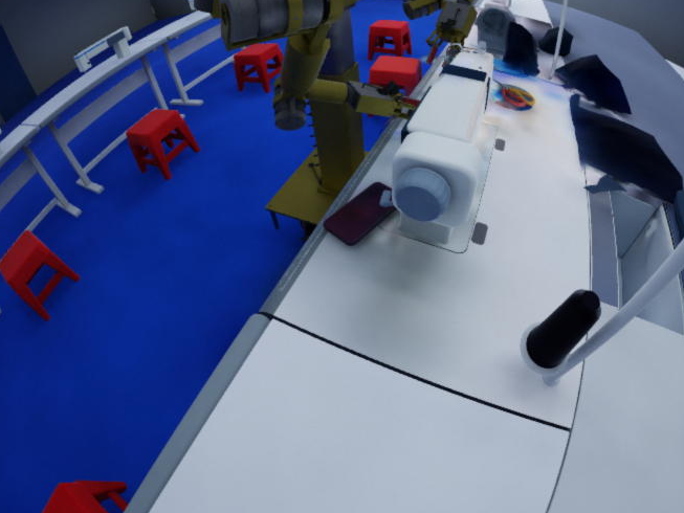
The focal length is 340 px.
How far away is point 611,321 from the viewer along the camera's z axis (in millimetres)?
297

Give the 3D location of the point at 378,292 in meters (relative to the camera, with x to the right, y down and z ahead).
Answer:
(0.060, 0.059, 0.564)

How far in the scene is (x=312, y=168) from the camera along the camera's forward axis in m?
1.506

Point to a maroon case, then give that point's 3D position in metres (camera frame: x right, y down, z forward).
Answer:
(356,218), at (0.028, -0.073, 0.651)

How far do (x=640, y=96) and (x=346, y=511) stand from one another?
1.786 meters

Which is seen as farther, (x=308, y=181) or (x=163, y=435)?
(x=308, y=181)

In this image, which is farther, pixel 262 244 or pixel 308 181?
pixel 262 244

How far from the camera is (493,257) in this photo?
58.5cm

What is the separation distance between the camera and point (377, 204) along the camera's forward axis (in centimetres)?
66.8

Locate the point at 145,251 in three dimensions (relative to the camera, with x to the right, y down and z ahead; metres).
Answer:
(-1.083, -0.025, 1.684)

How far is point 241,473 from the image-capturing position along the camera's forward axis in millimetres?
400

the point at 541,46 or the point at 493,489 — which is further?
the point at 541,46

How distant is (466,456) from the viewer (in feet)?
1.287

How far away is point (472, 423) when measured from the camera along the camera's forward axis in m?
0.420

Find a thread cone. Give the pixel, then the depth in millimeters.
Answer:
(551, 336), 342 millimeters

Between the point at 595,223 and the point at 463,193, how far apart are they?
0.431 meters

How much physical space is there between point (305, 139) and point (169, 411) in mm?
1765

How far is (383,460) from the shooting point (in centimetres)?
40.4

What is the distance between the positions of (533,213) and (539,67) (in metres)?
0.932
